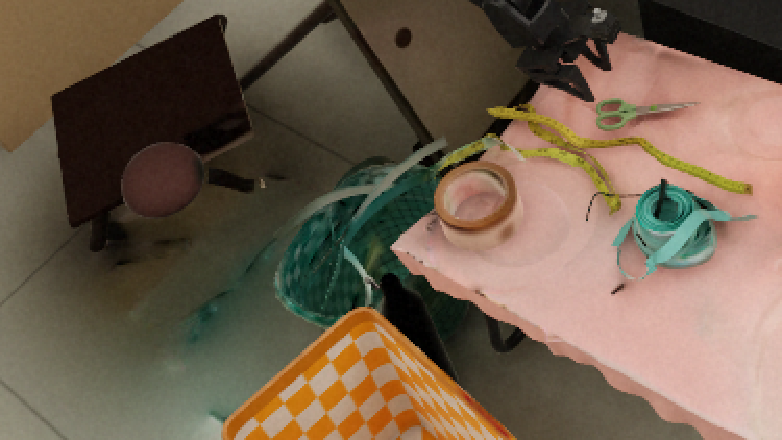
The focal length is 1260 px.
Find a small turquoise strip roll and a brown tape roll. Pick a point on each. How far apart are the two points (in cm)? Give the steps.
Small turquoise strip roll: at (655, 222), depth ≈ 140.9 cm
Brown tape roll: at (445, 197), depth ≈ 152.5 cm
Gap across the image ≈ 23.6 cm
Depth gap = 152.5 − 140.9 = 11.6 cm
Straight-line distance = √(gap across the image² + depth gap²) = √(23.6² + 11.6²) = 26.3 cm
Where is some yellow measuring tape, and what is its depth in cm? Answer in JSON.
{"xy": [743, 188], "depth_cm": 147.4}
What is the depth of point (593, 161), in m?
1.563
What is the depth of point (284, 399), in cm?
151.9
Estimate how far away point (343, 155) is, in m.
2.079
